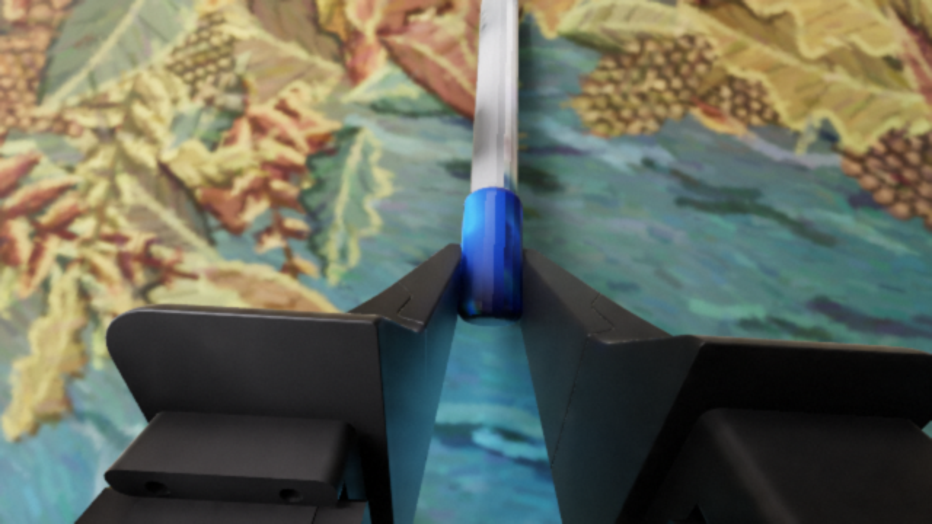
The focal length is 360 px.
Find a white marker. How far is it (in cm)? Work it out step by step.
Position in the image: (488, 130)
Opposite edges: (476, 96), (518, 97)
Size in the image = sqrt((518 - 476)^2 + (97 - 96)^2) = 42 px
Physical size ≈ 1.4 cm
Depth = focal length * physical size / size in the image = 360 * 1.4 / 42 = 12.0 cm
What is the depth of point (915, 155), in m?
0.14
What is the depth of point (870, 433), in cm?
3.8
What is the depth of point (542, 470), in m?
0.13
